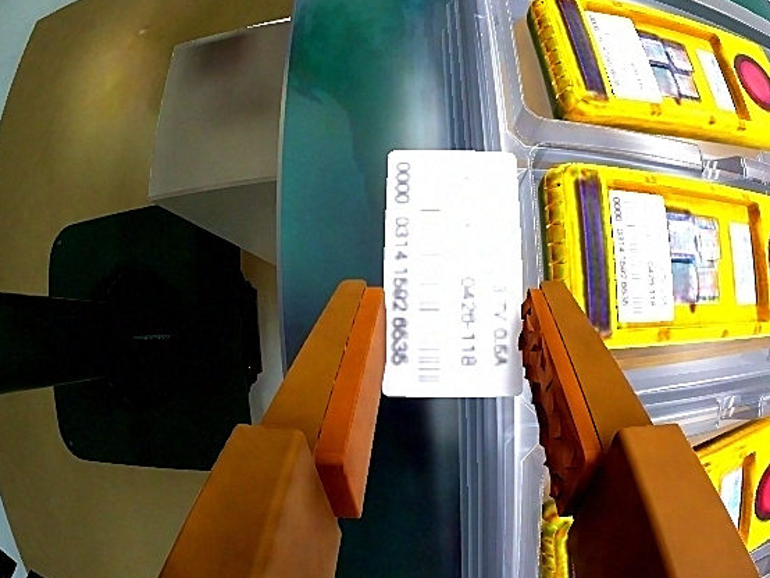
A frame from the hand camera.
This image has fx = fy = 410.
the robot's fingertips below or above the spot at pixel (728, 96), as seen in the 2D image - below
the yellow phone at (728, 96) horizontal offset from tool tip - 13.2 centimeters right
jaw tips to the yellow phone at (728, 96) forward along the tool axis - 11.3 centimeters
